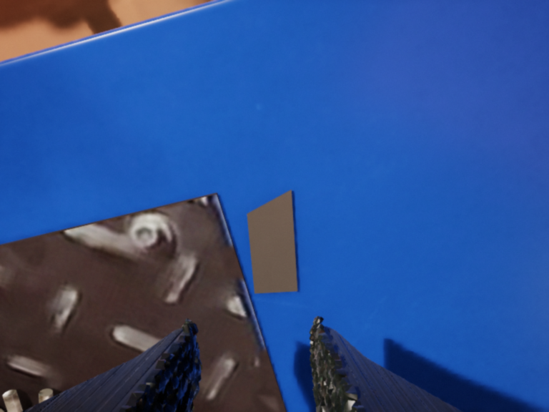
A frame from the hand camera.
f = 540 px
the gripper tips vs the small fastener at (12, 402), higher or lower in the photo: higher
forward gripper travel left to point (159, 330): 47 mm
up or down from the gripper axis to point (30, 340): down
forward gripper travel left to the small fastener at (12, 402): 42 mm
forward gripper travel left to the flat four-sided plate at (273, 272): 46 mm
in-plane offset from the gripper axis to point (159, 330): left: 39 mm; down: 28 mm
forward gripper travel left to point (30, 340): 47 mm
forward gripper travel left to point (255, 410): 47 mm
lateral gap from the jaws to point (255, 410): left: 3 mm
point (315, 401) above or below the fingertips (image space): below
